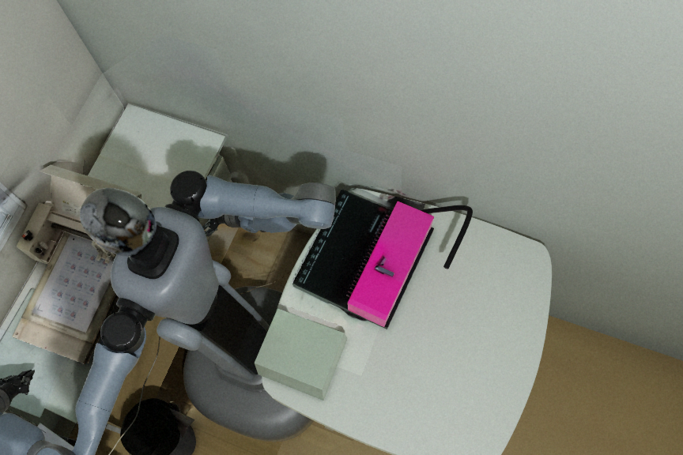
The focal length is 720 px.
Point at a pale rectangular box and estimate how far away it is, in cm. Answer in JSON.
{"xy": [296, 355], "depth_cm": 213.7}
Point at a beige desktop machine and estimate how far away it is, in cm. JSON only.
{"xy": [73, 192], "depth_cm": 233.8}
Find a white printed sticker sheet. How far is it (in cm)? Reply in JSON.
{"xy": [63, 298], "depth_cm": 235.0}
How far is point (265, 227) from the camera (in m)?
2.069
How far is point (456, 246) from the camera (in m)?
2.022
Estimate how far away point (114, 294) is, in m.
2.334
